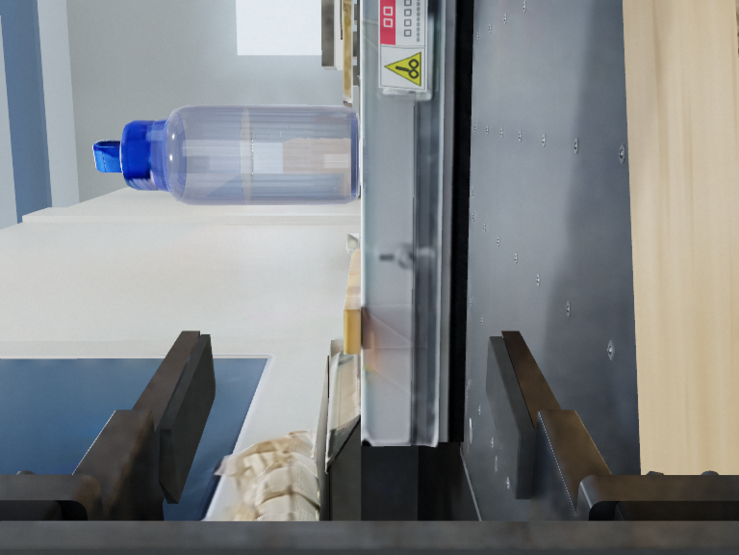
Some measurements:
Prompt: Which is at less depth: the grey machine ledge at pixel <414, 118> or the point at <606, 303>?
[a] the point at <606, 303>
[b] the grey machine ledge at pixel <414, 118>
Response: a

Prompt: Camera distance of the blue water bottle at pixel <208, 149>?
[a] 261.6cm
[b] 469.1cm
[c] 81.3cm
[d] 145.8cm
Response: c

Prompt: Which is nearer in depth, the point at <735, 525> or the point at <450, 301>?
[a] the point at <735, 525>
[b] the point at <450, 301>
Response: a

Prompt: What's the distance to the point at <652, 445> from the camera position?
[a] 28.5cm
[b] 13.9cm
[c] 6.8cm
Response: a

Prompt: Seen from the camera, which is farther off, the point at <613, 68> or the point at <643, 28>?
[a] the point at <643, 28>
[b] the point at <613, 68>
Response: b

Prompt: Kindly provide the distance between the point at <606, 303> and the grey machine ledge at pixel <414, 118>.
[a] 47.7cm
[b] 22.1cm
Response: a

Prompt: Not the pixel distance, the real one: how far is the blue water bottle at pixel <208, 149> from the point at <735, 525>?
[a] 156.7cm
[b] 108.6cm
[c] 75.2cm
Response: c

